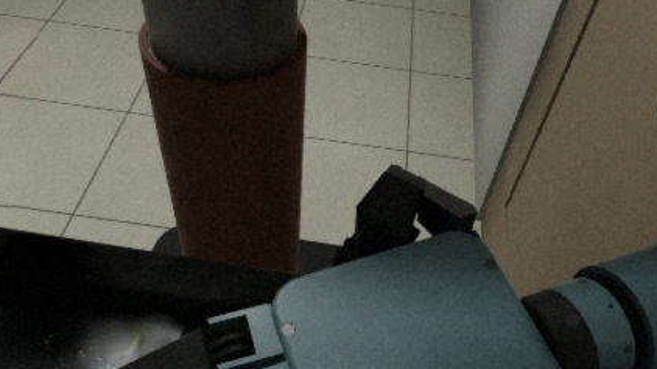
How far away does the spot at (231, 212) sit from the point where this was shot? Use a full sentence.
From where the picture was taken, the spot at (231, 212) is about 62.2 cm away.
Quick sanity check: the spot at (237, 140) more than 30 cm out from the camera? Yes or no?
Yes
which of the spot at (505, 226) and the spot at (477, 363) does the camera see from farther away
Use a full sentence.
Of the spot at (505, 226) and the spot at (477, 363), the one sitting further away is the spot at (505, 226).
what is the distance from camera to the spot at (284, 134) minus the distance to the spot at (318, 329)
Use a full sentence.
The additional distance from the camera to the spot at (284, 134), beyond the spot at (318, 329), is 38.2 cm.
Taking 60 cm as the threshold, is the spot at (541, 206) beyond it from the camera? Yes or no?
Yes
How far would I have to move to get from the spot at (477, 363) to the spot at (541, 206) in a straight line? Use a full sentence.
distance from the spot at (477, 363) to the spot at (541, 206) is roughly 99.5 cm
